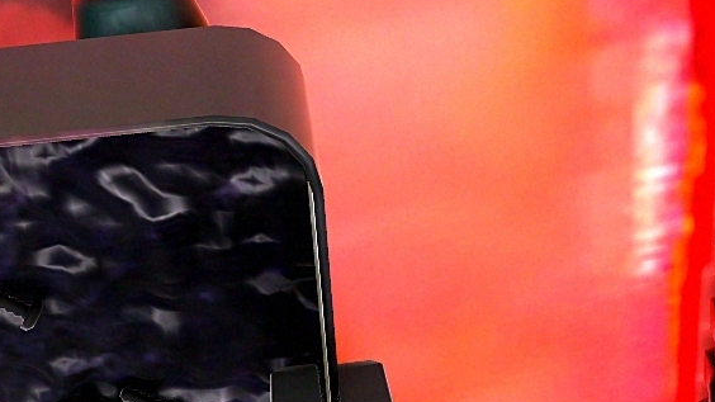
- What's the camera depth reading for point [519, 401]?
- 0.36 m, roughly.
- What's the camera depth reading for point [345, 58]?
- 0.27 m, roughly.
- What's the camera depth reading for point [550, 136]?
- 0.29 m, roughly.
- What's the camera depth reading for point [403, 288]?
- 0.32 m, roughly.
- What's the camera depth reading for point [127, 119]?
- 0.13 m, roughly.
- What's the camera depth reading for point [458, 19]?
- 0.26 m, roughly.
- Range to point [315, 395]?
- Point [315, 395] sits about 0.16 m away.
